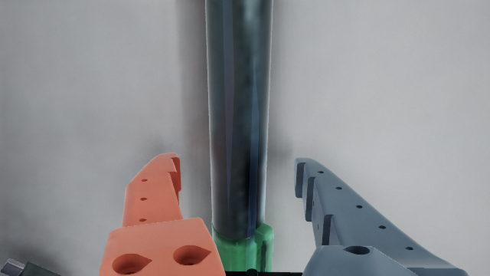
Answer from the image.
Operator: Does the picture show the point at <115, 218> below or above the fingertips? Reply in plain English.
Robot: The point at <115, 218> appears below the fingertips in the picture.
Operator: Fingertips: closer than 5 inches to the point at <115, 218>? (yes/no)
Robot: Yes.
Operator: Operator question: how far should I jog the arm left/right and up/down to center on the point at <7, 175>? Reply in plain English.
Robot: In the wrist camera view, aligning the jaws with the point at <7, 175> takes a move of 3.1 inches left and 0.4 inches down.
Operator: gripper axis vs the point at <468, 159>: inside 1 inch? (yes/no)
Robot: No.
